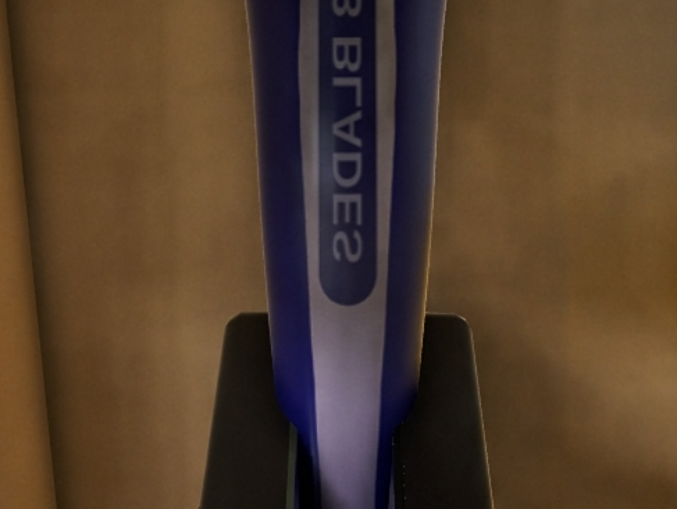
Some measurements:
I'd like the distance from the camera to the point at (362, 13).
About 6.6 centimeters.
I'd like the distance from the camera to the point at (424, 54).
About 6.8 centimeters.
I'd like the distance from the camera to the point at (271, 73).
About 6.8 centimeters.
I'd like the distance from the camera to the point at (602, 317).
About 11.5 centimeters.
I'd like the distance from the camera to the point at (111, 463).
About 13.5 centimeters.
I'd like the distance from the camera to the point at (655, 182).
About 10.9 centimeters.
